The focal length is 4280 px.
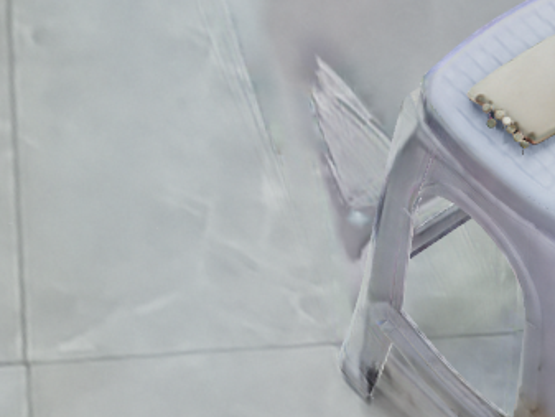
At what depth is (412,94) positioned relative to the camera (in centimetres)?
451.8

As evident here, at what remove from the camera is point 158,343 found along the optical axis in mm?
4855

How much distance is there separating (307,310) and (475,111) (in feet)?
1.684

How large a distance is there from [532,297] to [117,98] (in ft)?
2.677

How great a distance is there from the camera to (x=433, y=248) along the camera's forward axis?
194.47 inches

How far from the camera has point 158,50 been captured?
5141 millimetres

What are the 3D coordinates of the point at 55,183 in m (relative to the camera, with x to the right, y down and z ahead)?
(-0.261, -0.029, 5.008)

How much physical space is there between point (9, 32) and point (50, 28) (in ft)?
0.164

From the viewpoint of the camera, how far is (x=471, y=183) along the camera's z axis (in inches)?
174.97

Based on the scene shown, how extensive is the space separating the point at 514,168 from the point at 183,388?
0.594 metres

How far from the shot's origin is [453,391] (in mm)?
4639

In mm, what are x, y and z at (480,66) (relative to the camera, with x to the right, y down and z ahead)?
(212, -149, 4488)

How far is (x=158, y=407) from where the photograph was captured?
15.735 feet

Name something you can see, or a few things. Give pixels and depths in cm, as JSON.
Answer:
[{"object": "beige tapered slab", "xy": [541, 78], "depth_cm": 445.4}]

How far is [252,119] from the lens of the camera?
5069 mm
